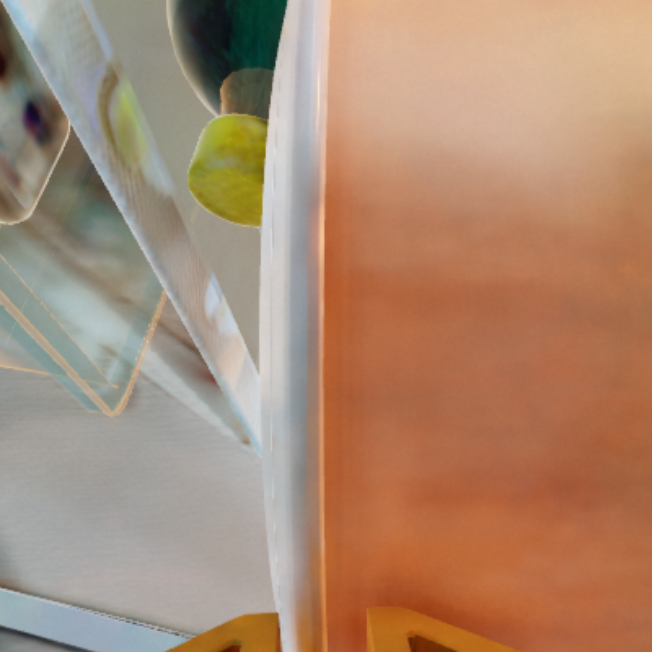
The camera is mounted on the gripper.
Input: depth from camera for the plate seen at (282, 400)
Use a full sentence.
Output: Seen from the camera, the plate seen at (282, 400) lies at a depth of 8.6 centimeters.
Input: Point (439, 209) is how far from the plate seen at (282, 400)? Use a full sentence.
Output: Measured point to point, the plate seen at (282, 400) and point (439, 209) are 2.8 centimeters apart.
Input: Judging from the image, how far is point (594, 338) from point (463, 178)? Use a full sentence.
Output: Point (594, 338) and point (463, 178) sit about 2.3 centimeters from each other.
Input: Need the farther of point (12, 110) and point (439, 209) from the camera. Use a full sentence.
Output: Of the pair point (12, 110) and point (439, 209), the one farther out is point (12, 110).
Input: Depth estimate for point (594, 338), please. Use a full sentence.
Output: Point (594, 338) is at a depth of 8.8 centimeters.
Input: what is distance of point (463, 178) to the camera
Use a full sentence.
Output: The depth of point (463, 178) is 9.0 centimeters.
